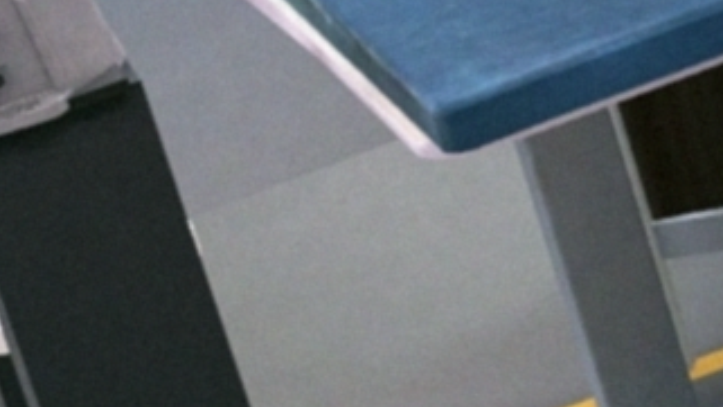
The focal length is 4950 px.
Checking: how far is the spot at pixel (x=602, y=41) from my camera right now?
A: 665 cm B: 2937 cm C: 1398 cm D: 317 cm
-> D
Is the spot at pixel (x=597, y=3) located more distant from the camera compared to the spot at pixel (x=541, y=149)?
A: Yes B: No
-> B
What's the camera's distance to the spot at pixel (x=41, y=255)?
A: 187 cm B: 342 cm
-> B
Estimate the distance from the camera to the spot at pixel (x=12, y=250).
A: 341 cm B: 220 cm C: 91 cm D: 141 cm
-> A
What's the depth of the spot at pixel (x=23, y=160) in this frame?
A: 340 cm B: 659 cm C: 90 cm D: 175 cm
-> A
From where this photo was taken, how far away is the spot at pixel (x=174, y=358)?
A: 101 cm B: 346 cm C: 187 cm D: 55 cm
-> B
